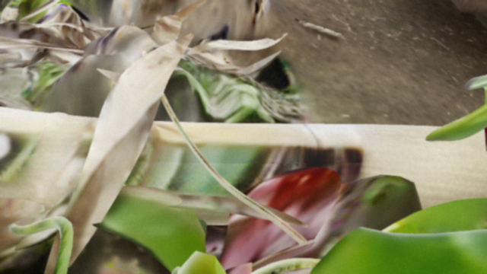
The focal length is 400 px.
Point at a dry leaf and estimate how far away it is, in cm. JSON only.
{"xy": [141, 95], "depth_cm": 22.8}
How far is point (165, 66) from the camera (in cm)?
25.2
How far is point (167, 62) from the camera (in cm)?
25.5
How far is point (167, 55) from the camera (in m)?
0.261
